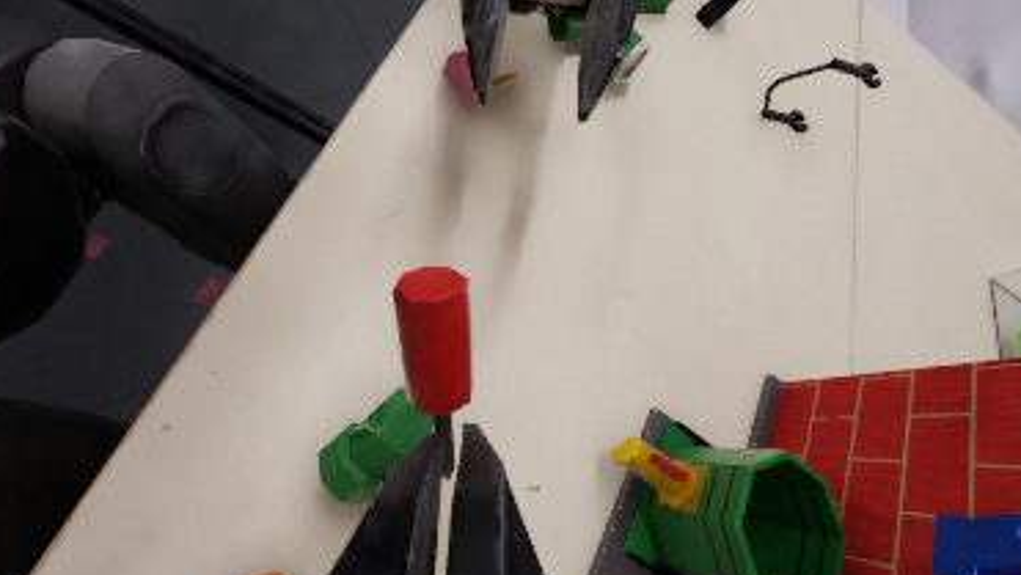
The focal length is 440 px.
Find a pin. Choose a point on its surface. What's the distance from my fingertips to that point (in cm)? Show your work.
Where the fingertips would meet: pixel (441, 440), depth ≈ 9.9 cm
Pin: pixel (430, 361), depth ≈ 7.9 cm
Forward = object depth - fingertip depth = 7.9 - 9.9 = -2.0 cm
Right of the fingertips ≈ 0.0 cm
Down from the fingertips ≈ -1.9 cm
Straight-line distance = sqrt(forward^2 + right^2 + down^2) = sqrt((-2.0)^2 + 0.0^2 + (-1.9)^2) = 2.8 cm
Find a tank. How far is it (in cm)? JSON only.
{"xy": [774, 507], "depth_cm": 22.5}
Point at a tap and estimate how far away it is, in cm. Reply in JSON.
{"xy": [681, 480], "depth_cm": 20.2}
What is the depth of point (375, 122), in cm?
24.2
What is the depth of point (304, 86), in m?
1.069
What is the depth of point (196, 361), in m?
0.182
